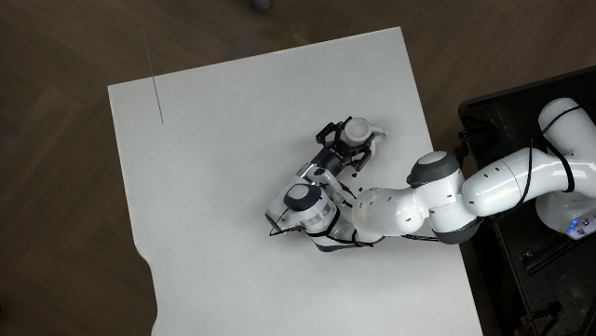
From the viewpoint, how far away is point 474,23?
5008 mm

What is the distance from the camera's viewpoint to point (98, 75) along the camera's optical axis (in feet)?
16.376

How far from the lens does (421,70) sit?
16.232 feet

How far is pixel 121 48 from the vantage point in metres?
5.028

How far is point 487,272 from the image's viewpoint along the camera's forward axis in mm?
4589

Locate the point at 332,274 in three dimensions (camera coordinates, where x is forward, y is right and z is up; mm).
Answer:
(3901, 88, -267)

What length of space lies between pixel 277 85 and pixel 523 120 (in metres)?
0.657

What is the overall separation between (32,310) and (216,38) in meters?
1.060

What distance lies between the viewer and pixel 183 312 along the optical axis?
3.880 meters

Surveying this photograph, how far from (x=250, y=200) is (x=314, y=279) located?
10.75 inches

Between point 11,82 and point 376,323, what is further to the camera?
point 11,82

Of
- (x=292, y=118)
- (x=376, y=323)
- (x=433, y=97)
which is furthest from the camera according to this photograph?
(x=433, y=97)

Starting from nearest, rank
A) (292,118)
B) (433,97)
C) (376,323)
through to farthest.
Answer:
(376,323) → (292,118) → (433,97)

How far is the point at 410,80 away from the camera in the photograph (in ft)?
13.505

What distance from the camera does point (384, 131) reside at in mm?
3986

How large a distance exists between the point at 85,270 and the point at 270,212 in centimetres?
109.8

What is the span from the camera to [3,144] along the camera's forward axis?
4905 mm

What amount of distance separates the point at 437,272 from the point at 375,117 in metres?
0.459

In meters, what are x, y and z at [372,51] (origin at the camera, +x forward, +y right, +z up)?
(4.158, 0.198, 0.310)

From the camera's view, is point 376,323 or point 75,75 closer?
point 376,323

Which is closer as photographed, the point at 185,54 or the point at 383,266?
the point at 383,266

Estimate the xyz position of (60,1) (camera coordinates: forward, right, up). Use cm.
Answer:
(511.0, -77.9, 54.6)

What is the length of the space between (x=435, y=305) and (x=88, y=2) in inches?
72.66
